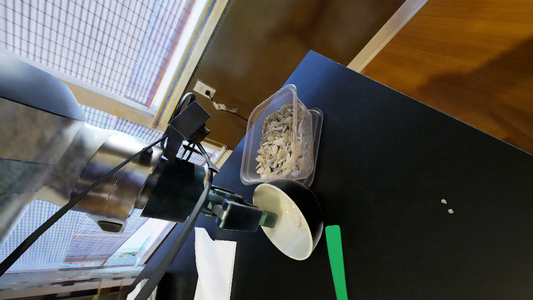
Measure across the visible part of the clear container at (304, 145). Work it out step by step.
Physical span ~ 14.2 cm
Opposite edges: (245, 135), (312, 133)
Apparent span = sqrt((312 - 245)**2 + (135 - 133)**2) = 67 px
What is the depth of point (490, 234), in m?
0.140
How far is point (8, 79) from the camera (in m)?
0.080
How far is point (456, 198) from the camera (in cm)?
16.1
